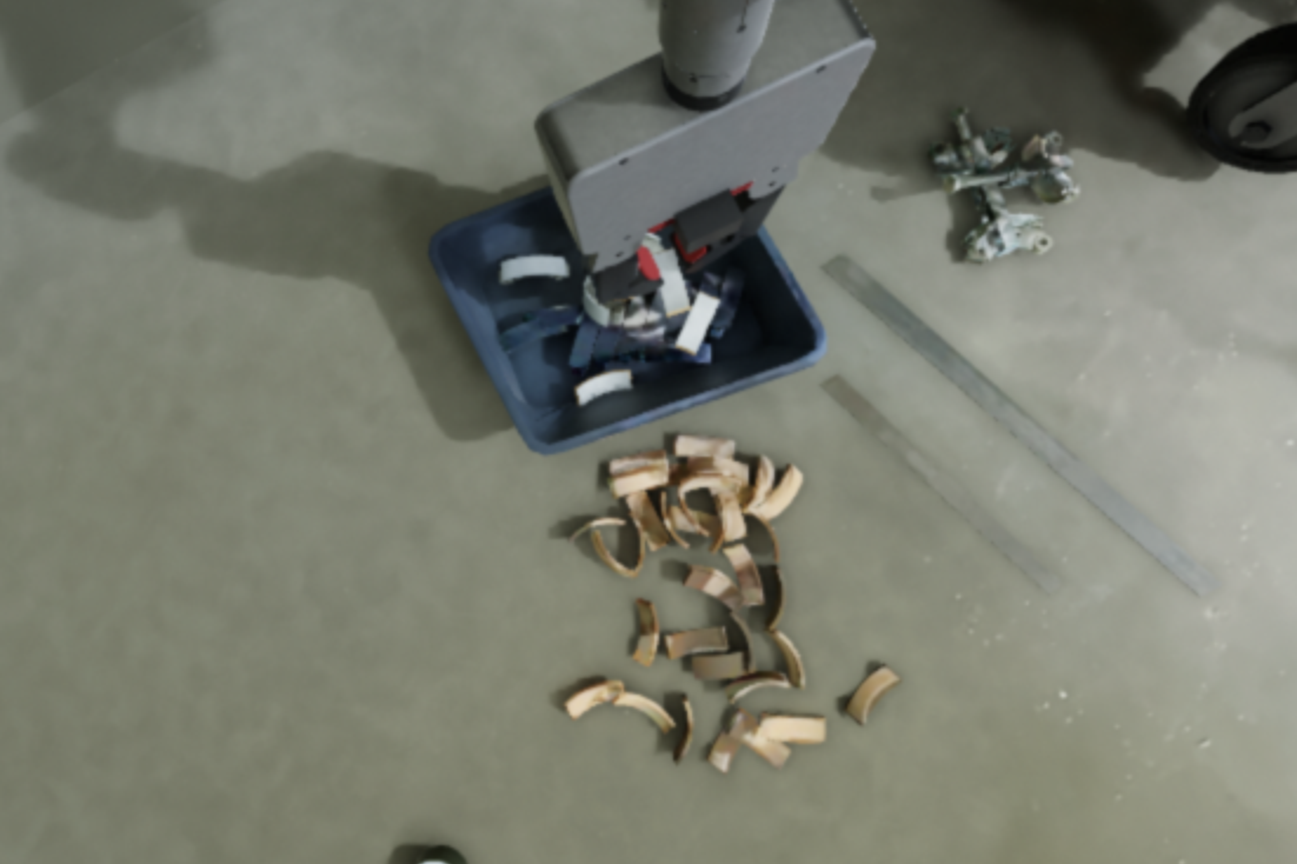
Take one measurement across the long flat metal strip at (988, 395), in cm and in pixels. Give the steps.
True size ≈ 50.2 cm
Endpoints: (832, 259), (1211, 590)
Size in the image = sqrt((1211 - 832)^2 + (590 - 259)^2) = 503 px
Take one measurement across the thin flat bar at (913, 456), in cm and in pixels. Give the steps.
True size ≈ 30.9 cm
Endpoints: (828, 379), (1057, 588)
Size in the image = sqrt((1057 - 828)^2 + (588 - 379)^2) = 310 px
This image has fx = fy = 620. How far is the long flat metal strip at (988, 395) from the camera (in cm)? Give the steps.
Distance = focal length * true size / size in the image = 620 * 50.2 / 503 = 61.9 cm
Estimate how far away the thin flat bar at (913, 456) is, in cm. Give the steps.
Distance = focal length * true size / size in the image = 620 * 30.9 / 310 = 61.8 cm
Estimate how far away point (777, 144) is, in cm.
38.2
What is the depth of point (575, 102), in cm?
32.1
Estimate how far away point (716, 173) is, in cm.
38.3
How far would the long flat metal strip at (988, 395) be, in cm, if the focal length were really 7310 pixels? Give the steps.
Distance = focal length * true size / size in the image = 7310 * 50.2 / 503 = 729.5 cm
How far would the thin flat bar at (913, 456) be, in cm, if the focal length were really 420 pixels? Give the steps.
Distance = focal length * true size / size in the image = 420 * 30.9 / 310 = 41.9 cm
